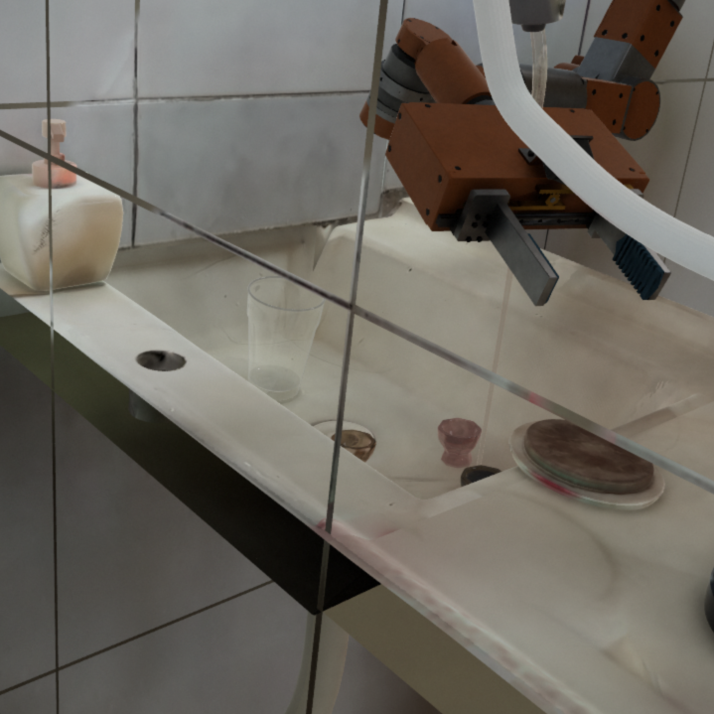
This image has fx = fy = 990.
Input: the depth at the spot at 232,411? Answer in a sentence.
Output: The distance from the camera to the spot at 232,411 is 637 millimeters.
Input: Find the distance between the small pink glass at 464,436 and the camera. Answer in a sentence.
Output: The small pink glass at 464,436 appears at a camera distance of 806 millimeters.
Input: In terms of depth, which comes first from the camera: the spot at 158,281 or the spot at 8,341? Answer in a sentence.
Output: Of the spot at 158,281 and the spot at 8,341, the lower depth value goes to the spot at 8,341.
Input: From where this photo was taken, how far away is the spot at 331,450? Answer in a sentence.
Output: In this image, the depth of the spot at 331,450 is roughly 609 millimeters.
